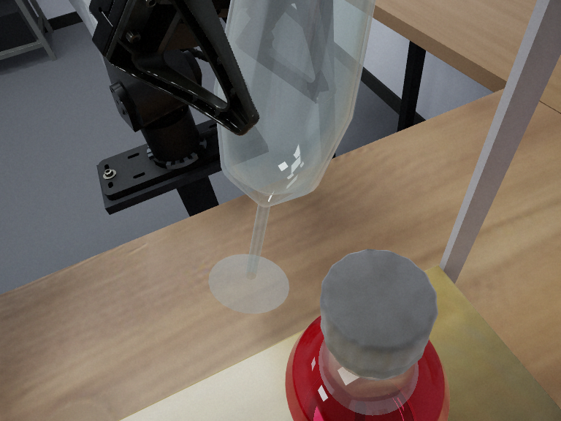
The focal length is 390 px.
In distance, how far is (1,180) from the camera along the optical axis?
5.622ft

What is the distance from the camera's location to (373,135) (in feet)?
5.28

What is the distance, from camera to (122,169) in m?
0.49

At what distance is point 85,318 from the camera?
0.38 meters

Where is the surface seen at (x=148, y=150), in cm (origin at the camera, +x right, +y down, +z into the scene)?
(-16.4, -7.4, 49.1)

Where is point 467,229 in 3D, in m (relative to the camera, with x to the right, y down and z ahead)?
(0.074, 0.007, 0.157)

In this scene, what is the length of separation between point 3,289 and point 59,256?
0.20 metres

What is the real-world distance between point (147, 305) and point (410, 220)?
0.897ft

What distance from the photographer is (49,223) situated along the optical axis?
4.978ft

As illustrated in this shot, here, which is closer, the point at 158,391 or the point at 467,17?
the point at 158,391

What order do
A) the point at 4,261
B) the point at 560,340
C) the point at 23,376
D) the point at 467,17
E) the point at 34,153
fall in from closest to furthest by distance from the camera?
the point at 560,340 < the point at 23,376 < the point at 467,17 < the point at 4,261 < the point at 34,153

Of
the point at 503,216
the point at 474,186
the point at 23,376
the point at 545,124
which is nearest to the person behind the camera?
the point at 474,186

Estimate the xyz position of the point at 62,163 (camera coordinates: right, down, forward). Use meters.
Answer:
(-0.960, -0.207, 1.736)

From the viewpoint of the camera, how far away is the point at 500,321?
328 mm

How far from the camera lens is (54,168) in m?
1.72

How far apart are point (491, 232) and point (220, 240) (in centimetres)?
26.9

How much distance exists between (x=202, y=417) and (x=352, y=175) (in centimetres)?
34.1

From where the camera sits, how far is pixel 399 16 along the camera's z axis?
0.67 meters

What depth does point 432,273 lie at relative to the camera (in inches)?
6.98

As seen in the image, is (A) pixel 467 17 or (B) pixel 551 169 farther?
(A) pixel 467 17

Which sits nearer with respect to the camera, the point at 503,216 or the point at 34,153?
the point at 503,216

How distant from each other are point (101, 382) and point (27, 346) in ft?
0.29

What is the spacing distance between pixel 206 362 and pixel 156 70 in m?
0.24
